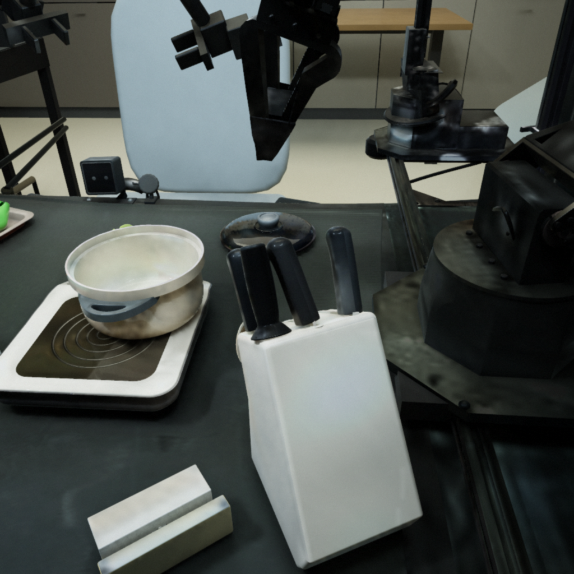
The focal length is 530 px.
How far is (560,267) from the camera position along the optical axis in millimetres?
369

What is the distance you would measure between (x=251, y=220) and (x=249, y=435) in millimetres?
342

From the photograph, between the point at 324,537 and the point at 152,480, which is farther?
the point at 152,480

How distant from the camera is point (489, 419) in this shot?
374 mm

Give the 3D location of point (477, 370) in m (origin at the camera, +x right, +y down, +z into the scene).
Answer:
(0.145, 0.063, 0.403)

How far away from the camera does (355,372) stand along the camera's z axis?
0.296 metres

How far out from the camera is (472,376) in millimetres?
403

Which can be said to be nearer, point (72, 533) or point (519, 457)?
point (72, 533)

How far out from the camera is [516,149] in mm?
413

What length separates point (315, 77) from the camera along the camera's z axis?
273 millimetres

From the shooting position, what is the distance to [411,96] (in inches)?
33.13

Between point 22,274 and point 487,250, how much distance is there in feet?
1.634

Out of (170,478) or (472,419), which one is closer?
(170,478)

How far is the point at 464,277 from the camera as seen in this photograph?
1.260 ft

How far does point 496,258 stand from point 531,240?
52 mm

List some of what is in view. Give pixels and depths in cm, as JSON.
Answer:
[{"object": "toy kitchen knife", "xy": [283, 258], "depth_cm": 29.6}, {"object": "white toy pot", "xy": [163, 284], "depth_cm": 41.5}, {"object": "toy sharpening steel", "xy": [266, 294], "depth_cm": 29.0}, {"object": "rectangular block", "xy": [179, 532], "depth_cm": 30.4}]

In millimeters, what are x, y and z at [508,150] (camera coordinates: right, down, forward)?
(175, -107, 416)

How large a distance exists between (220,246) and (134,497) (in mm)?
381
